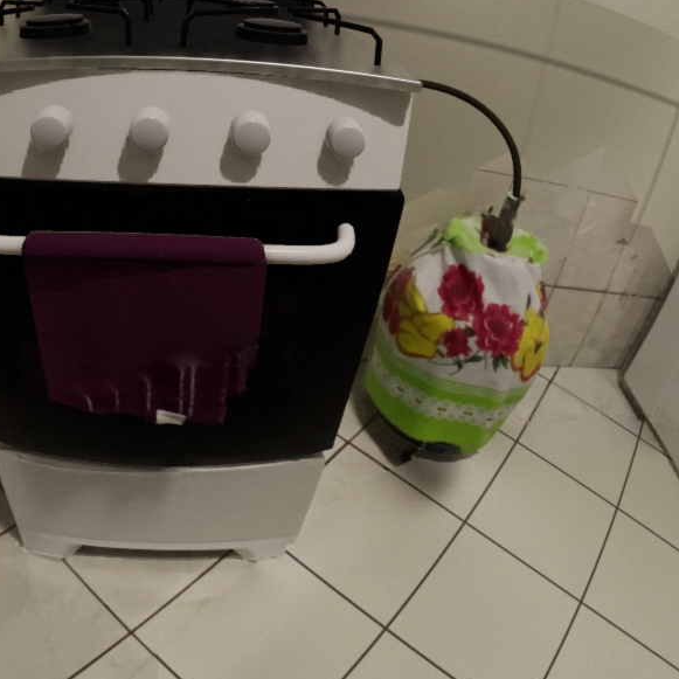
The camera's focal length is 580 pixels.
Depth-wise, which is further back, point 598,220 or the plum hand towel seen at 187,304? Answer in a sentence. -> I think point 598,220.
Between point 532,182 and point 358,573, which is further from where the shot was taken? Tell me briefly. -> Point 532,182.
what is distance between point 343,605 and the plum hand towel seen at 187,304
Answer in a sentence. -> I get 0.730m.
